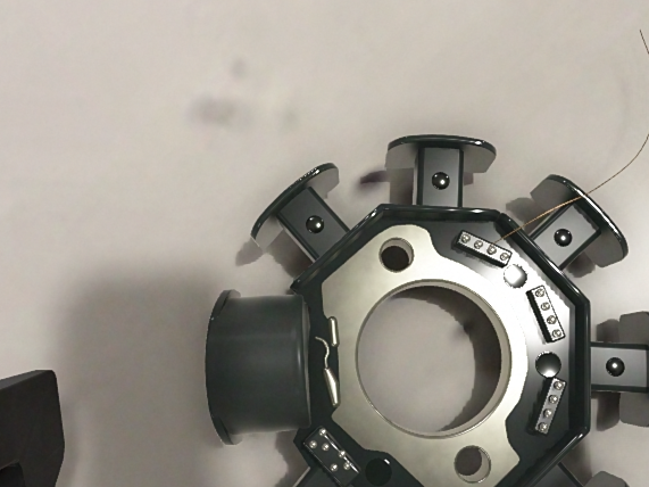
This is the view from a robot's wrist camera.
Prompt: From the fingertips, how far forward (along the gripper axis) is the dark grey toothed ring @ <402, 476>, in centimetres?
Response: Projected onto the approach axis, the distance from the fingertips to the dark grey toothed ring @ <402, 476> comes to 2.5 cm.

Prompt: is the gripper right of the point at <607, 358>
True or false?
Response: False.

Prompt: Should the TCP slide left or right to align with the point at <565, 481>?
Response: Horizontally, the point at <565, 481> is offset from the gripper to the right.

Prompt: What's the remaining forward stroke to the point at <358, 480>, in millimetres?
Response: The approach depth from the fingertips to the point at <358, 480> is about 25 mm.

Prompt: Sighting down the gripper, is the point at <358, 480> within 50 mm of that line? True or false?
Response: True.

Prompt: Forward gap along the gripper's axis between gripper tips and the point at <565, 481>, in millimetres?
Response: The point at <565, 481> lies ahead of the gripper tips, along the gripper axis, by 24 mm.

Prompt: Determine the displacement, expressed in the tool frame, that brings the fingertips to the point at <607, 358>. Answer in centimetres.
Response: The hand-frame displacement from the fingertips to the point at <607, 358> is 4.1 cm to the right, 1.1 cm down and 3.5 cm forward.

